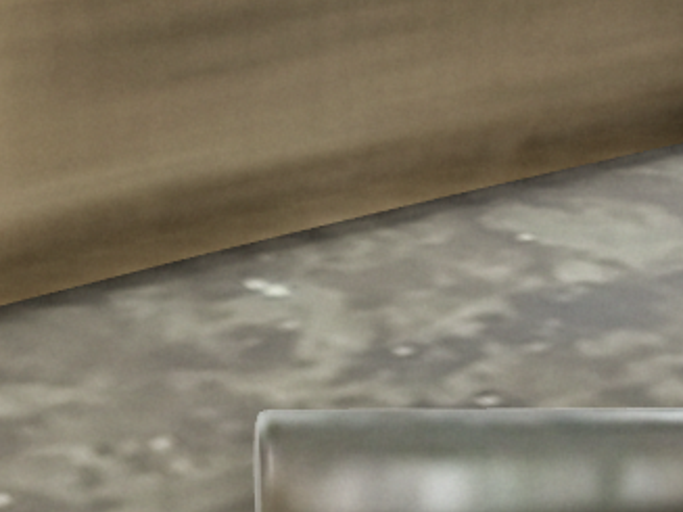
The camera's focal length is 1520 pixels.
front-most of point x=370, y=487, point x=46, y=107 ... Point x=370, y=487
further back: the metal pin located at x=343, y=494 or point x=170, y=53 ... Point x=170, y=53
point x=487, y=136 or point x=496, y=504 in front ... Point x=496, y=504
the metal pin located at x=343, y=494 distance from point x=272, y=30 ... 4 in
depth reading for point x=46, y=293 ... 10 in
